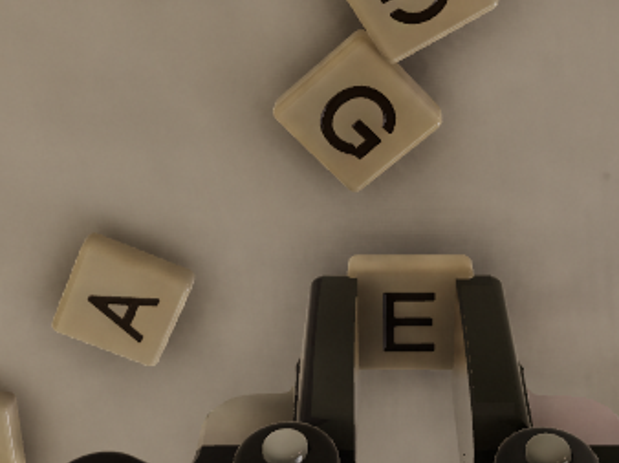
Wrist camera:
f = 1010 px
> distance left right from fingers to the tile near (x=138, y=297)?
Around 4.5cm to the left.
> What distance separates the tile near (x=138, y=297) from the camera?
Around 16.8cm.
